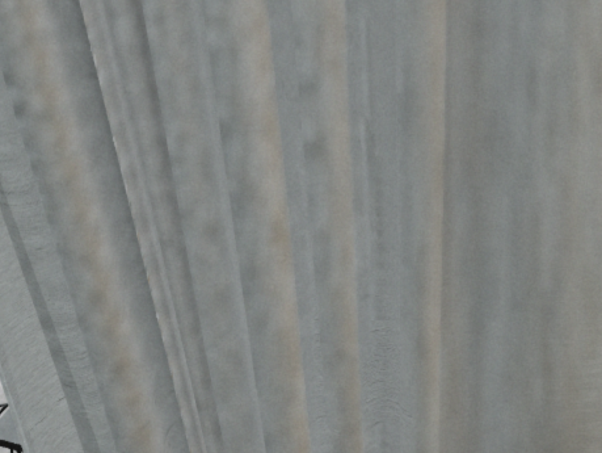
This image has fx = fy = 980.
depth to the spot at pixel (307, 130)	0.852 m
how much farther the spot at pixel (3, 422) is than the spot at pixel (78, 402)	0.707 m
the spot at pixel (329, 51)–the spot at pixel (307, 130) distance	0.079 m
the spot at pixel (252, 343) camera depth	0.970 m
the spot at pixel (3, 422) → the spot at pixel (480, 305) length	1.109 m
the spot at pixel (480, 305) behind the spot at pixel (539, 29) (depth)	0.244 m
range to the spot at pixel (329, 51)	0.803 m
